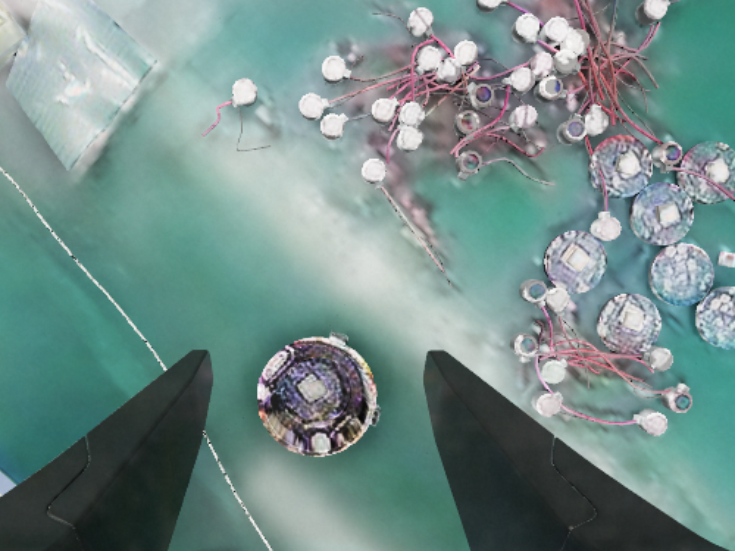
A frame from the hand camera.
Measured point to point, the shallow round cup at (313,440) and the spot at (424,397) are 41 millimetres apart.
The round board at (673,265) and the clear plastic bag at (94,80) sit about 202 millimetres from each other.
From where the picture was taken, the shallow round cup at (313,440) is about 136 millimetres away.
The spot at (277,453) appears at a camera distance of 139 millimetres.
